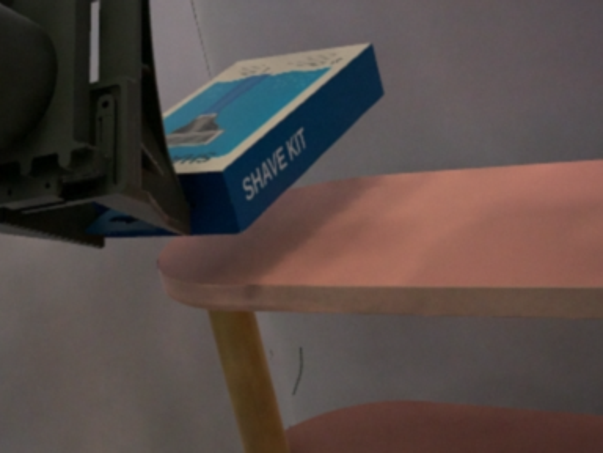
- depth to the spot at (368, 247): 50 centimeters
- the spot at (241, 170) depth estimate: 47 centimeters
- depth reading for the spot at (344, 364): 81 centimeters
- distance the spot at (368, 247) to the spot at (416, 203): 7 centimeters
